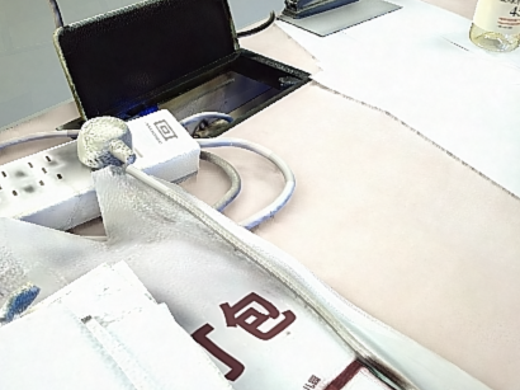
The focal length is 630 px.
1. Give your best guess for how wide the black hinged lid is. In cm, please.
To fit around the black hinged lid, the fingers should spread 9.4 cm.
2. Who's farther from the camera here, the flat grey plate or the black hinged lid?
Comparing the black hinged lid and the flat grey plate, the more distant object is the flat grey plate.
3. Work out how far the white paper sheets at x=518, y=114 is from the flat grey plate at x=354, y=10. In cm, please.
The distance from the white paper sheets at x=518, y=114 to the flat grey plate at x=354, y=10 is 30.4 cm.
